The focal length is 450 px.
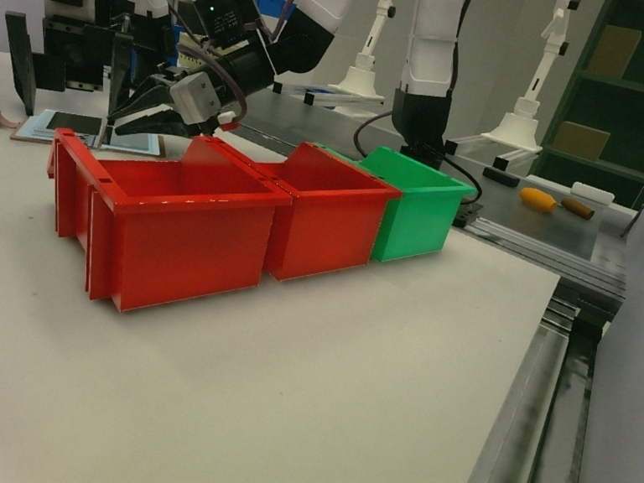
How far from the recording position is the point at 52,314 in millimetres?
269

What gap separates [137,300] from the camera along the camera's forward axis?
285 mm

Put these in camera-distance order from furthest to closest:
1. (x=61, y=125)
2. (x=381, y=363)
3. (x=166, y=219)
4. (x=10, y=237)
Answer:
(x=61, y=125) → (x=10, y=237) → (x=381, y=363) → (x=166, y=219)

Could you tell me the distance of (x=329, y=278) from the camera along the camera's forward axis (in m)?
0.389

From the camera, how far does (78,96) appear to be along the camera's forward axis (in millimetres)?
744

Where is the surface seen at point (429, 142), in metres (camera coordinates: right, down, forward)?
(0.143, -0.132, 0.593)

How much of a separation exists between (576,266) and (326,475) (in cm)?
48.8

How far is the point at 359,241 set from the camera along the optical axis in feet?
1.315

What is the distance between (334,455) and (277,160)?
52.0 centimetres

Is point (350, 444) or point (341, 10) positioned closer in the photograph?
point (350, 444)

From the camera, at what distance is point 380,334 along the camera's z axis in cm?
33.1

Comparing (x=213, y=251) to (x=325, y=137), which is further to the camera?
(x=325, y=137)

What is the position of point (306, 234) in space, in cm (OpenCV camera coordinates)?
(-1.2, -0.6, 35.4)

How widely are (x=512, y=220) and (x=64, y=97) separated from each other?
731 mm

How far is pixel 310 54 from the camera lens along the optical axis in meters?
0.536

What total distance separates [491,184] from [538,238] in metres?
0.272

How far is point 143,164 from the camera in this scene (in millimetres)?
405
